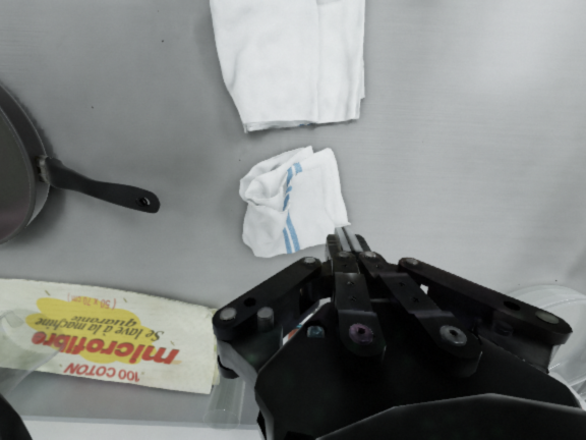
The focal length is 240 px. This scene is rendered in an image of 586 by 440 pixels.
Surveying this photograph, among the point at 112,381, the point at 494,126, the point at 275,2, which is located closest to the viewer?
the point at 275,2

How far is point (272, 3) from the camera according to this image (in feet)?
0.921

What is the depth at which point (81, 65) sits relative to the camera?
0.336 m

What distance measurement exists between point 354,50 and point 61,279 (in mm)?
663

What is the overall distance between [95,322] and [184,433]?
11.87 inches

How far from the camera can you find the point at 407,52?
32.8 cm

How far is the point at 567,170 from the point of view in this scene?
390mm

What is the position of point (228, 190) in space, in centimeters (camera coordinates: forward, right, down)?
(40.7, -10.9, -4.9)

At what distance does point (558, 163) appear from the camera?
0.385m

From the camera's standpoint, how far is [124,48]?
1.074 feet

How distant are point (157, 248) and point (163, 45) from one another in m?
0.324

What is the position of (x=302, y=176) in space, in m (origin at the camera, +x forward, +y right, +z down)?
(0.359, 0.014, -0.064)

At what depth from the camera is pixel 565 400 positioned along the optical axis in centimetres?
6.1

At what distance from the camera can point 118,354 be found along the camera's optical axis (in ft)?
1.849

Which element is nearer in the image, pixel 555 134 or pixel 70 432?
pixel 555 134

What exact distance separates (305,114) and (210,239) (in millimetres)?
272

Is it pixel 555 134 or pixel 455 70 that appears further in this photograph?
pixel 555 134
